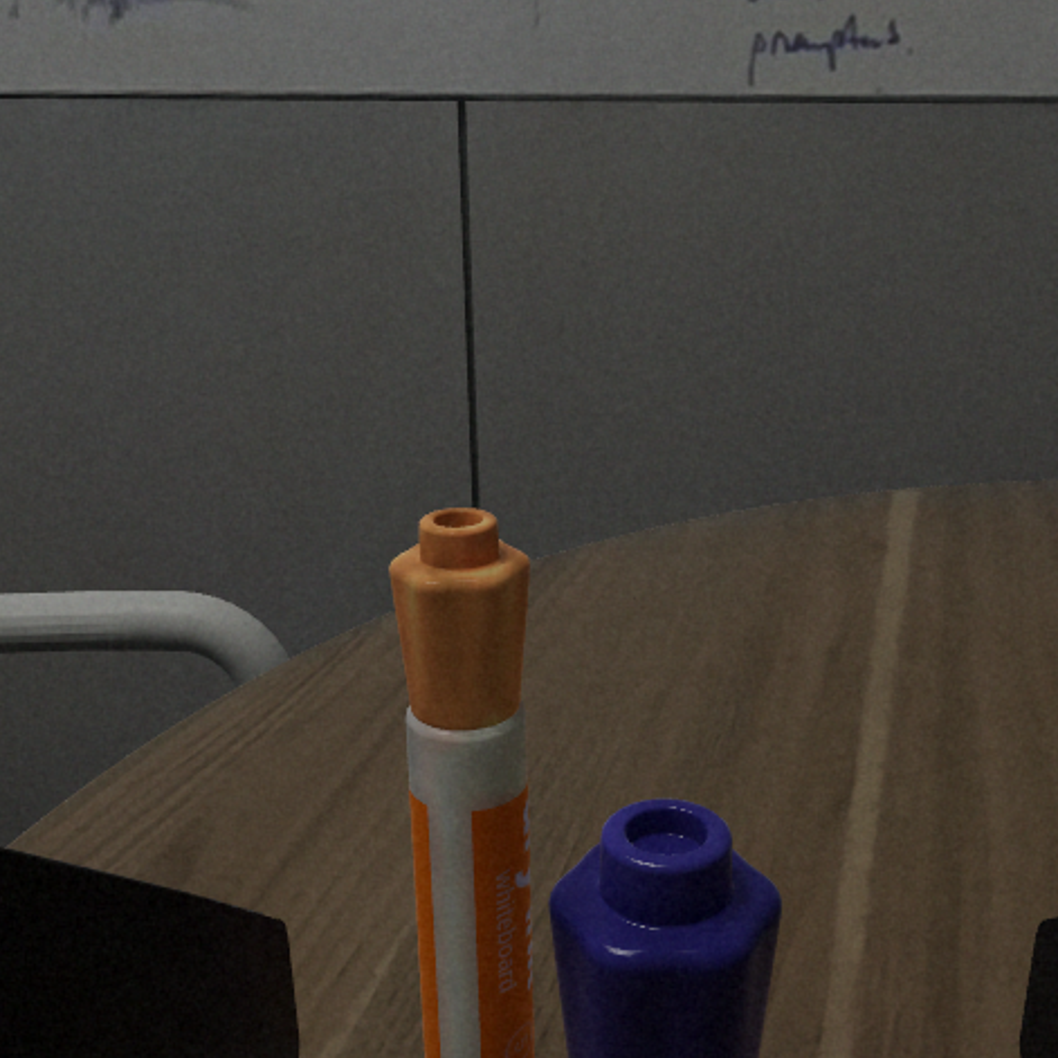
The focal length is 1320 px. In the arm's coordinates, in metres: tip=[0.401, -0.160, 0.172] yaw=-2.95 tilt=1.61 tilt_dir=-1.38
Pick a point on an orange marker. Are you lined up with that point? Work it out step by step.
Orange marker: pixel (472, 877)
Where the gripper would land, going straight down: below the image
Error right in the image ≈ -0.023 m
Error up in the image ≈ 0.090 m
Image right, in the arm's axes = (cos(yaw), sin(yaw)) = (cos(-2.95), sin(-2.95)) = (-0.982, -0.190)
Image up, in the arm's axes = (-sin(yaw), cos(yaw)) = (0.190, -0.982)
Move = error right · image right + error up · image up = -0.023 · (-0.982, -0.190) + 0.090 · (0.190, -0.982) = (0.040, -0.084) m
Goal = tip + move = (0.401, -0.160) + (0.040, -0.084) = (0.441, -0.244) m
Distance to move = √(0.040² + (-0.084)²) = 0.093 m
Lined up (within 0.02 m)? 0.093 ≥ 0.02, so no
